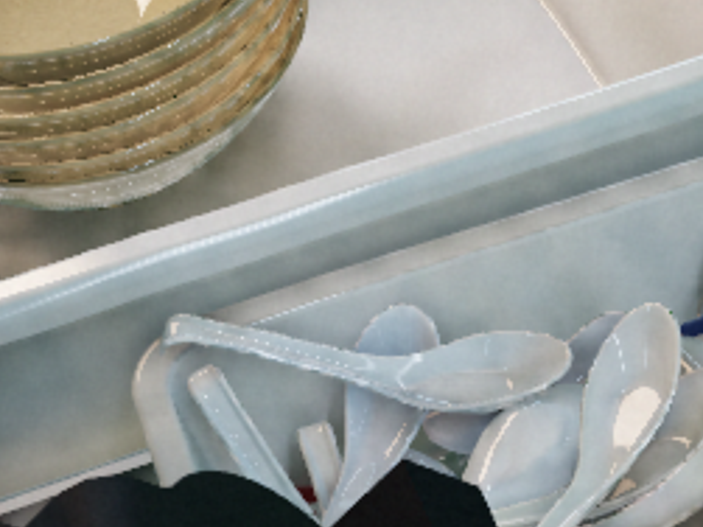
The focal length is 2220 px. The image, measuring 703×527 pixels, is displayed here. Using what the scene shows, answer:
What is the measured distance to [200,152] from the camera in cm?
98.2

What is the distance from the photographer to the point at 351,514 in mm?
480

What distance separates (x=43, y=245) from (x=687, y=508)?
366 mm

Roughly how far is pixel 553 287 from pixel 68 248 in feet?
0.822

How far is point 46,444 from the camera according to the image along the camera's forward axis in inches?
36.04

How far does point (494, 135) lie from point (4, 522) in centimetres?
27.3

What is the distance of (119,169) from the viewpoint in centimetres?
96.2

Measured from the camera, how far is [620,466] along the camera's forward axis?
2.760 feet

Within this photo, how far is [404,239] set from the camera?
2.990 feet

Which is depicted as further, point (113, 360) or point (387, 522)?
point (113, 360)

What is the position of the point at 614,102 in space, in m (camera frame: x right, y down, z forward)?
(0.104, -0.064, 0.874)

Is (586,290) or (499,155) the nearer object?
(499,155)

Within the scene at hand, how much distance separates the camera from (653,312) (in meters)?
0.860

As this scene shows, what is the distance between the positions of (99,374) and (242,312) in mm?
62

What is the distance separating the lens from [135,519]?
398 mm

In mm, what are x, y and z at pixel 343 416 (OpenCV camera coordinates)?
(-3, 64, 929)

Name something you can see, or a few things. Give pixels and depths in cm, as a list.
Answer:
- white spoon [611, 410]: 86.0 cm

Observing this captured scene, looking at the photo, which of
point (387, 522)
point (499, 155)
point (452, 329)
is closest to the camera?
point (387, 522)
